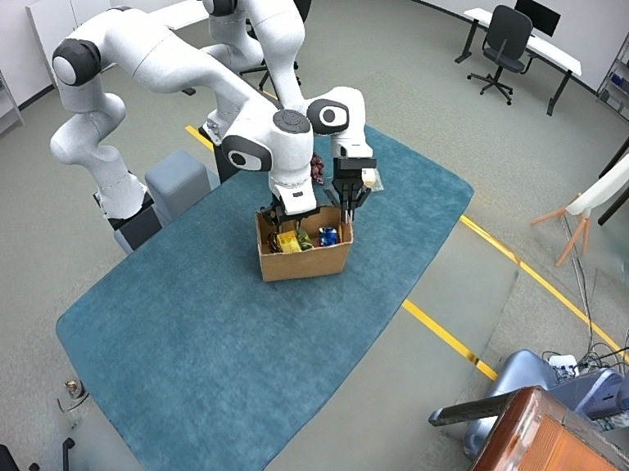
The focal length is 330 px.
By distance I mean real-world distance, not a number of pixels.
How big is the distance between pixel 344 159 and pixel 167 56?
0.442m

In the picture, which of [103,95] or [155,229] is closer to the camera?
[103,95]

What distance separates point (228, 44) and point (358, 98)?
0.442 meters

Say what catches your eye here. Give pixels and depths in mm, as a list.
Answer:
- chair (567, 208): 1748 mm

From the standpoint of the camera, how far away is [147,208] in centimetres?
101.6

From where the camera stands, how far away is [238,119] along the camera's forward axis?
0.605 meters

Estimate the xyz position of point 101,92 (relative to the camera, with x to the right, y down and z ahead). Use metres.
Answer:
(-0.524, -0.351, 0.632)

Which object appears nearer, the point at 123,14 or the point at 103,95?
the point at 123,14

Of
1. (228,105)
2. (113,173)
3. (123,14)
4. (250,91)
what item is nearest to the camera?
(123,14)

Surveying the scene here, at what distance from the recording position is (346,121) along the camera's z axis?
72.8 cm

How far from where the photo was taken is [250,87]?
62.1 cm

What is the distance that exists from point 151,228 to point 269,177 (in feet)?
2.149

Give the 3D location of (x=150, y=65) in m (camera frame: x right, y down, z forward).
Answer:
(-0.279, -0.288, 0.455)

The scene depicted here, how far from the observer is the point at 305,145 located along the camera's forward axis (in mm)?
572

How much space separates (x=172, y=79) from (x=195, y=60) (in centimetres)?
5.7

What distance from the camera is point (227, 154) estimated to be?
0.598 meters

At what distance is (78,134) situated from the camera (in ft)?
2.170

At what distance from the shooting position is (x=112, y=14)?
1.489 ft
